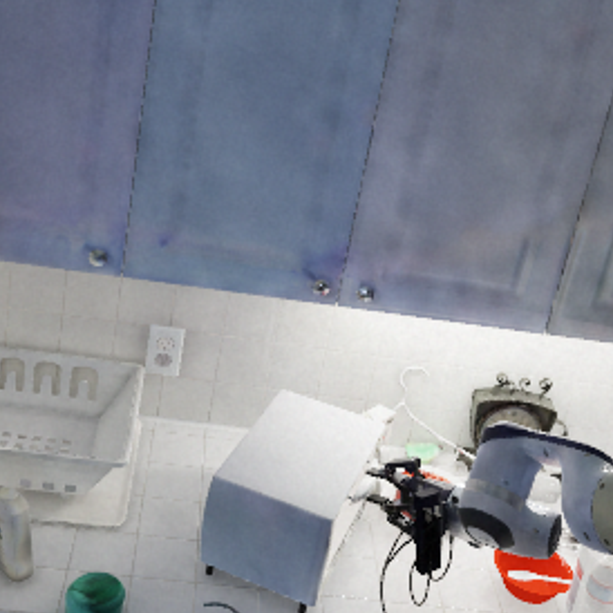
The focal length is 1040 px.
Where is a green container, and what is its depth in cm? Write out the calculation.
Location: (95, 591)
Endpoints: (65, 601), (124, 601)
Size in the image = 124 - 65 = 59 px
Real size ≈ 9.4 cm
Distance = focal length × real size / size in the image = 1040 × 9.4 / 59 = 165.7 cm
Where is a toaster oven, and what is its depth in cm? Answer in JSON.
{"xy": [271, 495], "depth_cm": 174.6}
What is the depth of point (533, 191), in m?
1.766
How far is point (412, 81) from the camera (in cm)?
168.6
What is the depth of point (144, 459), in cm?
212.2
